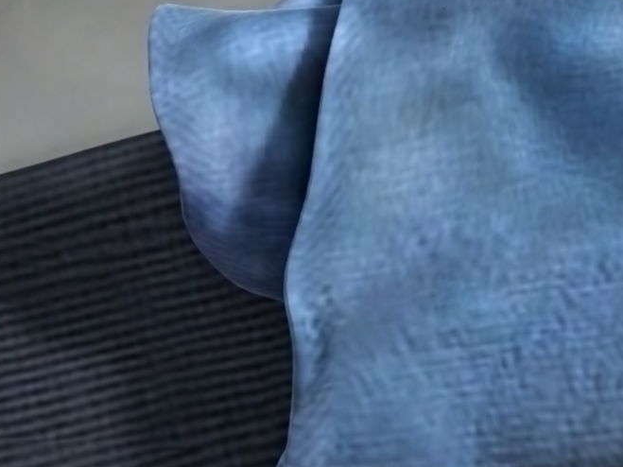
**How far does the camera sit from the blue cloth at x=604, y=137?
[A] 9 cm
[B] 33 cm
[C] 4 cm
[D] 17 cm**
[B] 33 cm

**Estimate how far from the lens the spot at x=362, y=252 is.
[A] 32 cm
[B] 17 cm
[C] 107 cm
[D] 58 cm**
[A] 32 cm

**Tell me the distance from the viewpoint to the spot at x=112, y=326.
[A] 70 cm
[B] 38 cm**
[B] 38 cm

**Distance of the spot at x=318, y=153 from camera < 10 cm?
[A] No
[B] Yes**
[A] No

**the spot at x=420, y=429 further than 50 cm from cam
[A] No
[B] Yes**
[A] No

